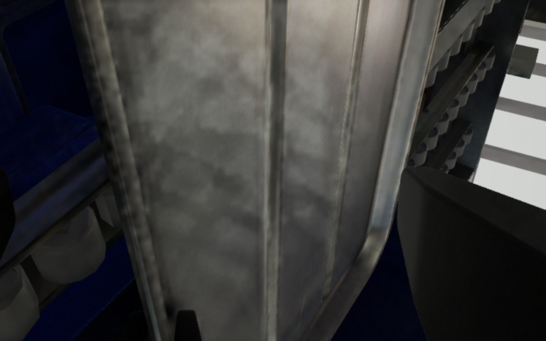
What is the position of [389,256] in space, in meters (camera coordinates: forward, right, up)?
(0.490, 0.099, -0.073)

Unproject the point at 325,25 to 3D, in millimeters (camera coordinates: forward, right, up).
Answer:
(142, 13, 36)

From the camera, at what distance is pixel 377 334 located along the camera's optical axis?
1.458 ft

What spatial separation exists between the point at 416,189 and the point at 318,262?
0.478 ft

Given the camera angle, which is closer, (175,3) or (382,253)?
(175,3)

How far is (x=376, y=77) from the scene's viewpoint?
19.5 centimetres

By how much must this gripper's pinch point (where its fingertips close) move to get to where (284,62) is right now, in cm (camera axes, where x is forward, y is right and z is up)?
(3.6, 1.3, 2.9)

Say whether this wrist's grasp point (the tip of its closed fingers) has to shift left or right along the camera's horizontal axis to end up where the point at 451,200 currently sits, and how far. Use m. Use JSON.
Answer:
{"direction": "right", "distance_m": 0.032}

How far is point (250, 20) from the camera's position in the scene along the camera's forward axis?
0.363ft

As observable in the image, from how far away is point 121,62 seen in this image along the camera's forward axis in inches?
3.31

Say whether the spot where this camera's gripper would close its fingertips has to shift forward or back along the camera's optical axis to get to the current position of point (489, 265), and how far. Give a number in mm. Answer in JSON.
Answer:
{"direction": "back", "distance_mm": 33}

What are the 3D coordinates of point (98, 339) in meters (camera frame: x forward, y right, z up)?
(0.298, -0.090, -0.087)

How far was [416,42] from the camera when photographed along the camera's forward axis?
0.207 m

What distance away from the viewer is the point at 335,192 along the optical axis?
210 millimetres

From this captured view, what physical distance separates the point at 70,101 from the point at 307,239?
0.827 m

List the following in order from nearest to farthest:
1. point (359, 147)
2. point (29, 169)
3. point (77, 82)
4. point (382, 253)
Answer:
point (359, 147) < point (382, 253) < point (29, 169) < point (77, 82)

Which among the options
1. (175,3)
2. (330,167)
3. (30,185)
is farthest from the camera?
(30,185)

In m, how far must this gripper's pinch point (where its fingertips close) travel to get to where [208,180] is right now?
0.027

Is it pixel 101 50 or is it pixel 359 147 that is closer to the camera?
pixel 101 50

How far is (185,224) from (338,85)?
7.0cm

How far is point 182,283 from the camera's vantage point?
0.424 ft

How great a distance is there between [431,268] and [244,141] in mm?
62

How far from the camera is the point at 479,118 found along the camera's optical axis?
3.352 feet

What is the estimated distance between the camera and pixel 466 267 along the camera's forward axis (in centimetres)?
6.6

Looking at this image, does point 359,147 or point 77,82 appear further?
point 77,82

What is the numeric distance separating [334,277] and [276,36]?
0.156 metres
